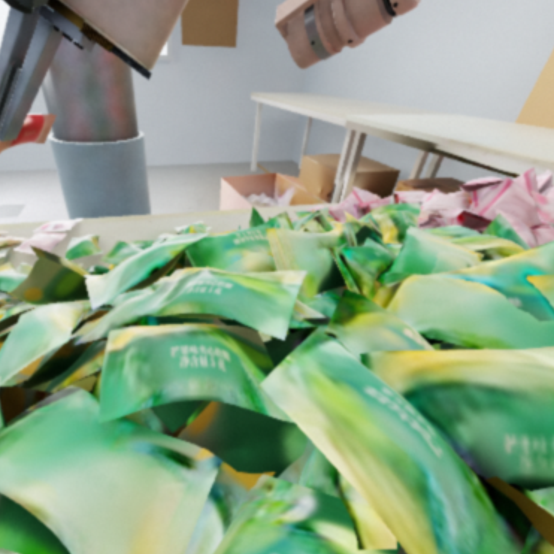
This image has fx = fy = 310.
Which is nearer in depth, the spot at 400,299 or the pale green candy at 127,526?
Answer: the pale green candy at 127,526
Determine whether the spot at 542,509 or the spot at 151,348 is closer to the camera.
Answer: the spot at 542,509
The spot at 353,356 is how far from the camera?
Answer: 0.118 m
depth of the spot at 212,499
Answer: 0.091 m
